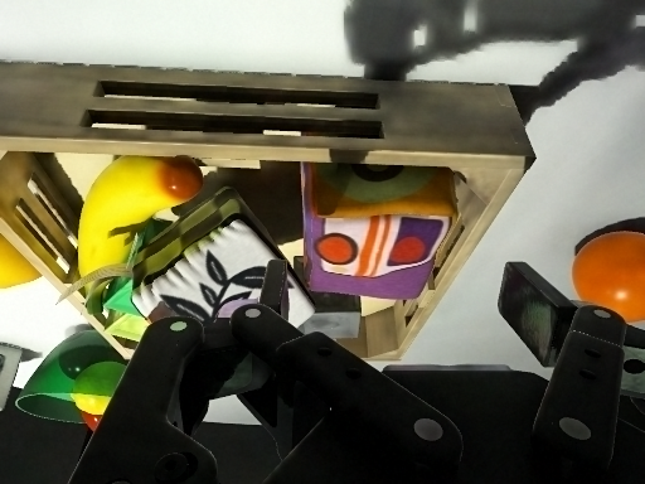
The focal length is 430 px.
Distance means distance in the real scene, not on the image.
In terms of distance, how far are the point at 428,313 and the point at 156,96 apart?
0.824ft

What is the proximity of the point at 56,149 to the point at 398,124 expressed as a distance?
15.8 centimetres

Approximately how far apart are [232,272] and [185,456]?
158 mm

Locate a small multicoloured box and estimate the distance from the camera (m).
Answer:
(362, 230), 0.195 m

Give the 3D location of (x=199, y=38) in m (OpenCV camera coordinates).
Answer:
(-0.059, -0.098, 0.205)

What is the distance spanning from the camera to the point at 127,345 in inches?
15.97

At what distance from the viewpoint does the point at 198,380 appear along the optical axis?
0.109 meters

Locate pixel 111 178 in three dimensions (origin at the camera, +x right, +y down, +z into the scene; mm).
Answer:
(-110, -33, 223)

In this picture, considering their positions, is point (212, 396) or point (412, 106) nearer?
point (212, 396)

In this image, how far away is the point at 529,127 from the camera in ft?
0.833

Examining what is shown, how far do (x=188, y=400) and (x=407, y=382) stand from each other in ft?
0.185

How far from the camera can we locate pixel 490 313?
0.477m

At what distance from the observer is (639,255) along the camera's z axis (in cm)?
30.7

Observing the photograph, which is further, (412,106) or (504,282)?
(412,106)

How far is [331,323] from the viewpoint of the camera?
1.152 ft

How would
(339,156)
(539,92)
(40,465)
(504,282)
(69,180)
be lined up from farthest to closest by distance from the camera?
(40,465), (69,180), (539,92), (339,156), (504,282)

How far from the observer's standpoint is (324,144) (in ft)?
0.637

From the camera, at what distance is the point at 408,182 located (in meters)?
0.198
